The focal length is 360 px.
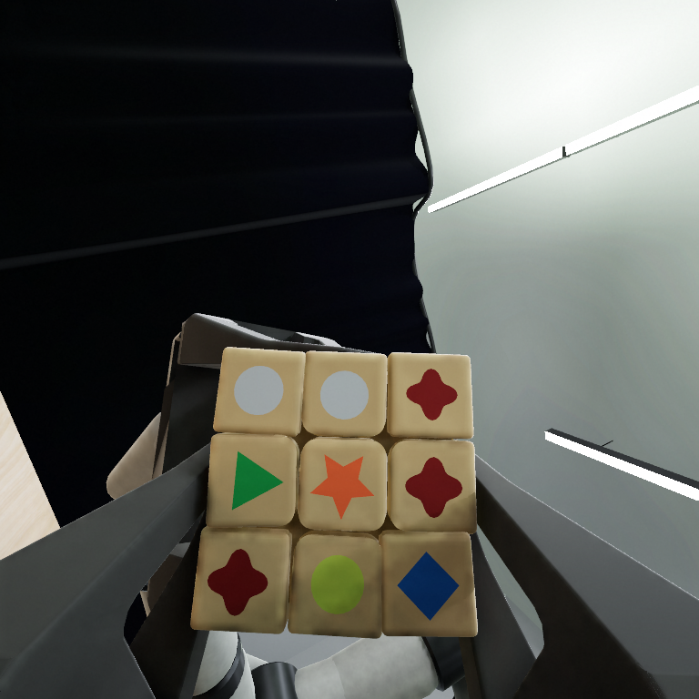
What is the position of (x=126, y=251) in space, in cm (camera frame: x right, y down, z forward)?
(-82.7, -36.4, 133.5)

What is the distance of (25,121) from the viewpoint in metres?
1.098

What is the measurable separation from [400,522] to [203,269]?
62.33 inches

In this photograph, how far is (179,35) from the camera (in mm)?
1258

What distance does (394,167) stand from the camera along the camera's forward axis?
5.109 ft

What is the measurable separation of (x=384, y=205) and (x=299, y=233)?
1.350ft

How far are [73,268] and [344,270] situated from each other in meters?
1.076

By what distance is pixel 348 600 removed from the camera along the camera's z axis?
7.1 centimetres

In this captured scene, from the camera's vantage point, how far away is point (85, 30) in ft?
3.818

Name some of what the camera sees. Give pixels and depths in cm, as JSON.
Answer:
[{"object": "wooden puzzle cube", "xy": [295, 514], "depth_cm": 7.6}]

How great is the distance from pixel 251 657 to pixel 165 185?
137.3 cm

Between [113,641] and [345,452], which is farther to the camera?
[345,452]

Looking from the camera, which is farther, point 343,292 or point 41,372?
point 343,292

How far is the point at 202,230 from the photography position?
4.371ft

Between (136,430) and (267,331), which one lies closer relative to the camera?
(267,331)

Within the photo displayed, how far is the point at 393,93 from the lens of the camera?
1.518 meters

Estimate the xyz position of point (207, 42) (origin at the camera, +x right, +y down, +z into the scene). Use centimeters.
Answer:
(-50.7, -110.0, 128.7)

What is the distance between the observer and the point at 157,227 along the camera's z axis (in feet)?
4.135
